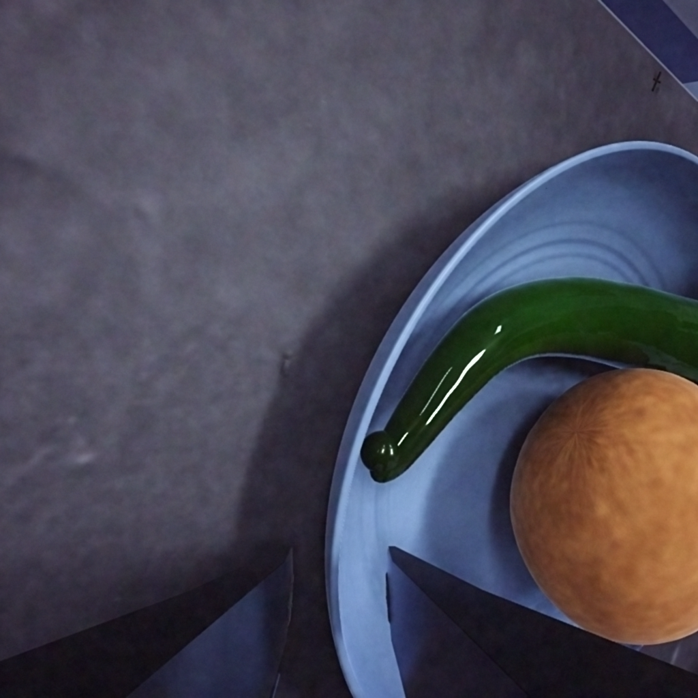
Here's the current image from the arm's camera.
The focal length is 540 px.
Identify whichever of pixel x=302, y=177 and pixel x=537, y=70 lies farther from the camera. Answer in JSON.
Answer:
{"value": "pixel x=537, y=70"}
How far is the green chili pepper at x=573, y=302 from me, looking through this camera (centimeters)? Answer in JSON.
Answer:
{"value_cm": 14.4}
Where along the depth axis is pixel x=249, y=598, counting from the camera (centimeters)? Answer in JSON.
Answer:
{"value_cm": 8.8}
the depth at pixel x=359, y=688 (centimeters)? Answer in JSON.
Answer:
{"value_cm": 13.3}
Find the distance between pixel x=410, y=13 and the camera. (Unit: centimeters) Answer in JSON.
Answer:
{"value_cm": 12.9}
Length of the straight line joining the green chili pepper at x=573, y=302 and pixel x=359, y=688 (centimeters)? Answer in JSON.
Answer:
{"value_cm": 11.3}
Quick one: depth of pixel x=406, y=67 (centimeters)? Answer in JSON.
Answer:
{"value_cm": 13.2}
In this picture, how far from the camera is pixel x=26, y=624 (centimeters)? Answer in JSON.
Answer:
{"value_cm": 11.6}
